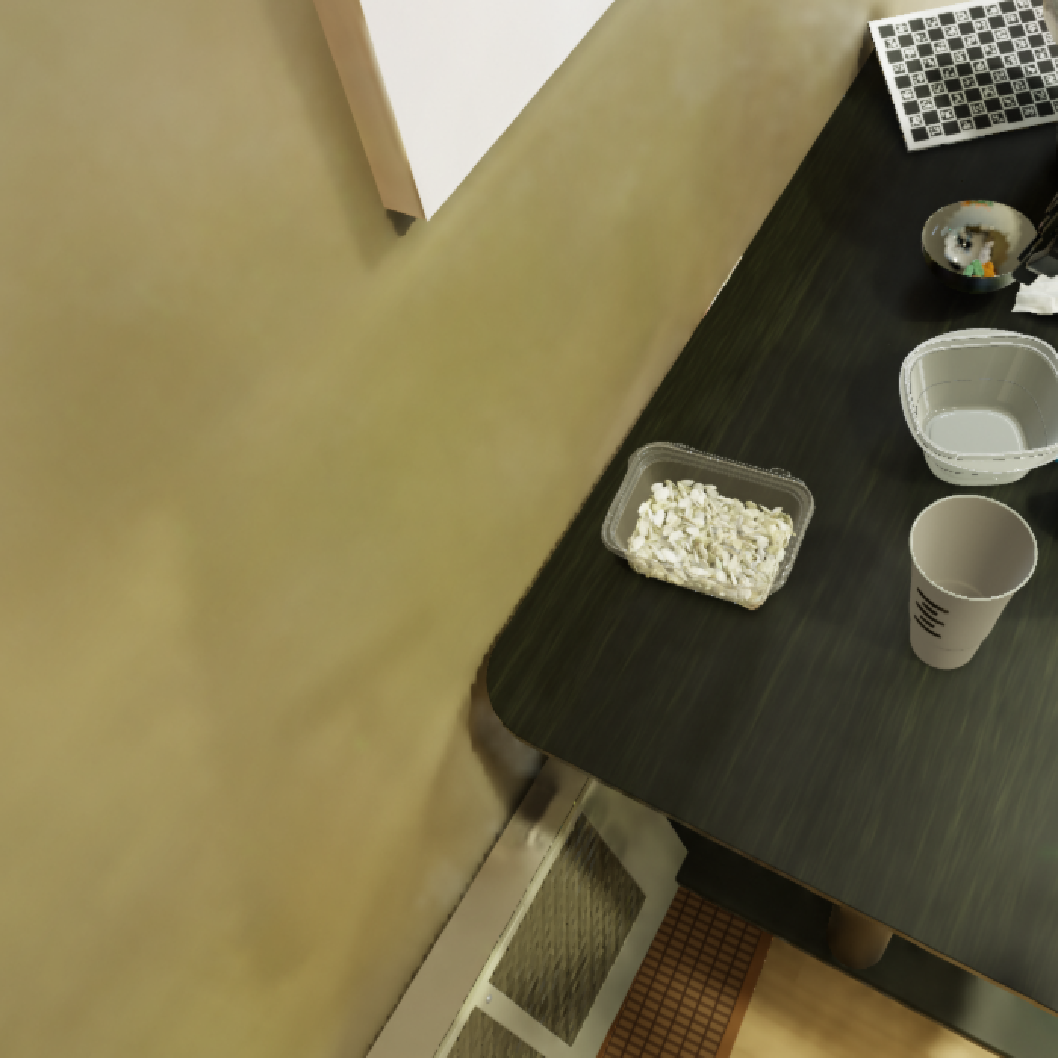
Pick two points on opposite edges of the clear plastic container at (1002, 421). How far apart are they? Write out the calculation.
Actual size ≈ 16.1 cm
Edge pixels: (965, 330), (1015, 479)
Apparent size = √((1015 - 965)² + (479 - 330)²) = 157 px
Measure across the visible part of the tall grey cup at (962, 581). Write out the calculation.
Actual size ≈ 8.8 cm
Edge pixels: (911, 581), (1025, 581)
Apparent size = 1025 - 911 = 114 px
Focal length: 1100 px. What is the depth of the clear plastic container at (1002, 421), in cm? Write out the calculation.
Depth = focal length × actual size / apparent size = 1100 × 16.1 / 157 = 112.8 cm
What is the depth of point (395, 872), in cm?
110.1
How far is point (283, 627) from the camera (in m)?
0.766
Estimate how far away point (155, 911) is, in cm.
75.4
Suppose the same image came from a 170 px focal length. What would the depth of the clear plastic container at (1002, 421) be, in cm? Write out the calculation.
Depth = focal length × actual size / apparent size = 170 × 16.1 / 157 = 17.4 cm
